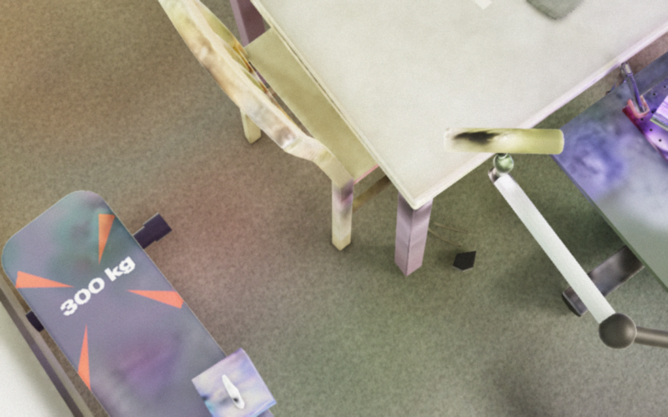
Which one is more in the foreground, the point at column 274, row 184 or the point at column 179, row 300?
the point at column 179, row 300
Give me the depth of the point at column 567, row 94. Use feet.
6.0 feet
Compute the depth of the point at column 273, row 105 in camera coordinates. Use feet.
5.8 feet
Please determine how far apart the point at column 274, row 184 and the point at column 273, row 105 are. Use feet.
2.8 feet
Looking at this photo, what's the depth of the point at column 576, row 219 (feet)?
8.3 feet
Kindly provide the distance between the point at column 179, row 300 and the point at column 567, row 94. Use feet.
3.0 feet
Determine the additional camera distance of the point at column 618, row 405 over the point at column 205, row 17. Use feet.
1.5 feet
